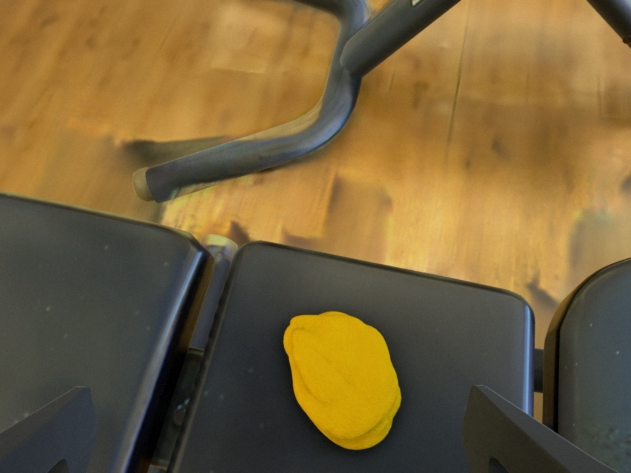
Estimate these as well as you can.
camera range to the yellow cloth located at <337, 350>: 30 centimeters
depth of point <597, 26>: 105 centimeters
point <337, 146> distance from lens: 96 centimeters
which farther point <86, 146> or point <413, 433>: point <86, 146>
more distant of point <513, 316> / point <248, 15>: point <248, 15>
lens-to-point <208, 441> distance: 30 centimeters
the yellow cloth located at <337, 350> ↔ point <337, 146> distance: 70 centimeters
